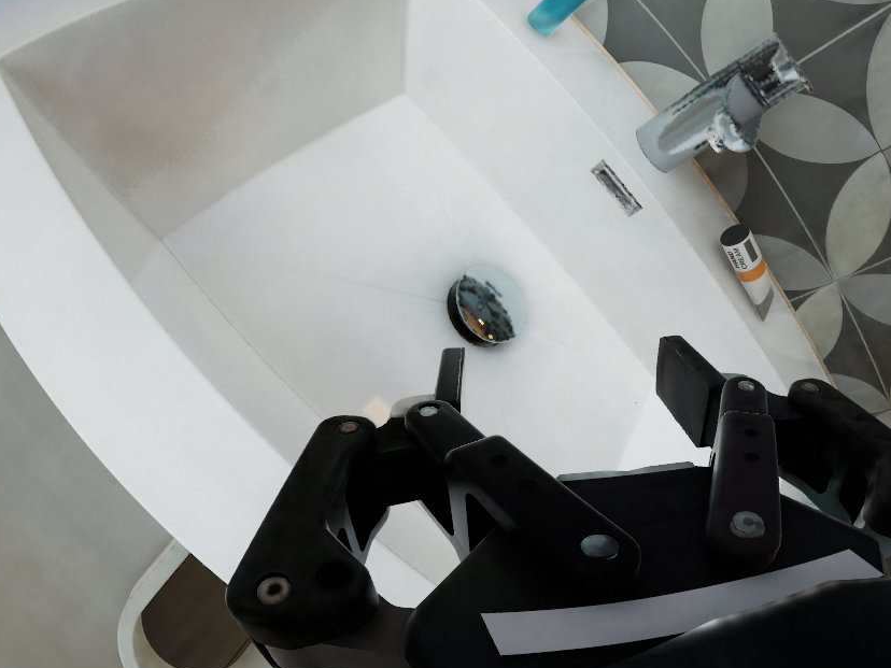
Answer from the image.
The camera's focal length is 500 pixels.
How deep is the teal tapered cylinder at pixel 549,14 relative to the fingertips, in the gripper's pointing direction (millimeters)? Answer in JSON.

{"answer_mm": 266}

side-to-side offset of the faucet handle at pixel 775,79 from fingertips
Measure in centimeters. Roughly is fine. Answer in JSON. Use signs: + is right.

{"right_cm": 20}

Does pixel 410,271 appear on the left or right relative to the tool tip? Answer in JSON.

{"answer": "left"}

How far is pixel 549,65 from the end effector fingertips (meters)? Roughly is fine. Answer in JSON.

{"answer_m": 0.29}

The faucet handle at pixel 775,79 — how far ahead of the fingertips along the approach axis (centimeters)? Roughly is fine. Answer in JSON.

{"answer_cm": 18}

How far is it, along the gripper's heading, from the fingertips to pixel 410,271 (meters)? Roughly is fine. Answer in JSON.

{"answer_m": 0.22}

